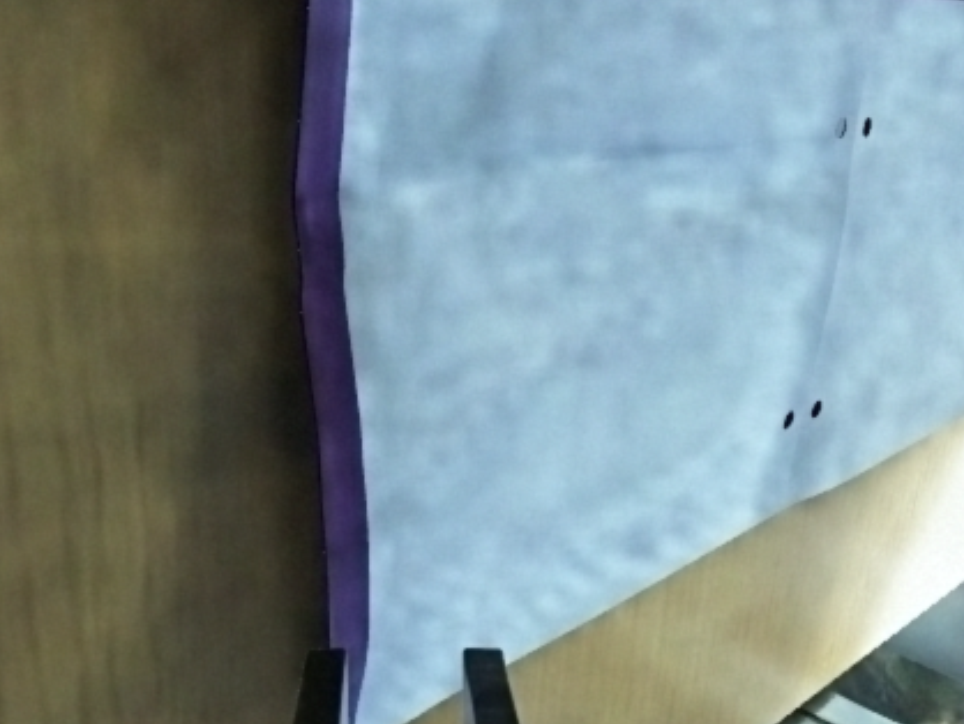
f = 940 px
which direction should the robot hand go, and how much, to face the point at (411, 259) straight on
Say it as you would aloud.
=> Right by zero centimetres, then up by seven centimetres
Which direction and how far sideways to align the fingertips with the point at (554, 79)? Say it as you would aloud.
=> Right by four centimetres
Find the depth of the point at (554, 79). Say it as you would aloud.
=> Twenty-three centimetres
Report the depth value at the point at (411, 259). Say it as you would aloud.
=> Twenty-one centimetres
